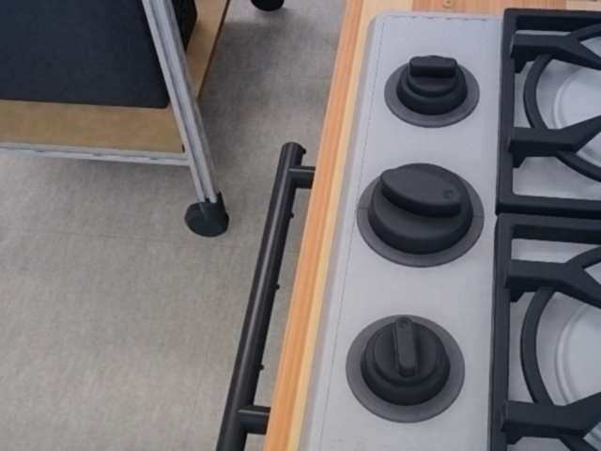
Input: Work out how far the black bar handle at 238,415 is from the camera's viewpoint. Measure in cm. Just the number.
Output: 42.3
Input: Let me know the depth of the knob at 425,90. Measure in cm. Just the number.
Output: 43.0
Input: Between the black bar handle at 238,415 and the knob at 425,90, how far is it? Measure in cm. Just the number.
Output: 18.4
